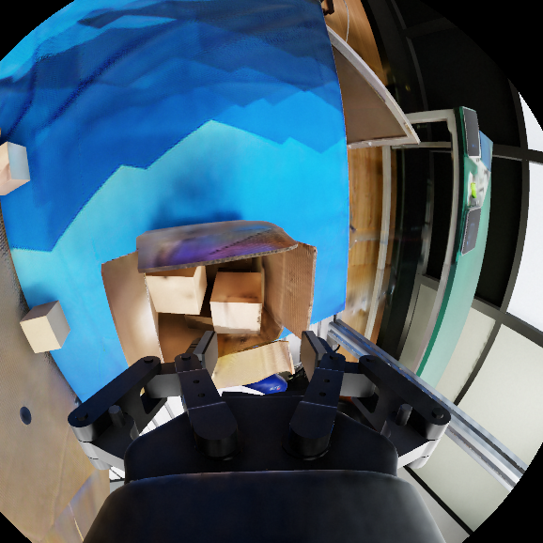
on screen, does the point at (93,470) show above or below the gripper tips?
below
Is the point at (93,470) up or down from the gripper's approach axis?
down
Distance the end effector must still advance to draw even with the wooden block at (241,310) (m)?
0.070 metres
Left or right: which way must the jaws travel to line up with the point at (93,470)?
left
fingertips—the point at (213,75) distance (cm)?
32.8 centimetres
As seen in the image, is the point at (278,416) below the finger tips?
yes
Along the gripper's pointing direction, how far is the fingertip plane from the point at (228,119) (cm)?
13.8 centimetres
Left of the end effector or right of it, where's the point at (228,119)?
left
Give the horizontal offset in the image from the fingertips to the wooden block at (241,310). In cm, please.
left: 1.6 centimetres
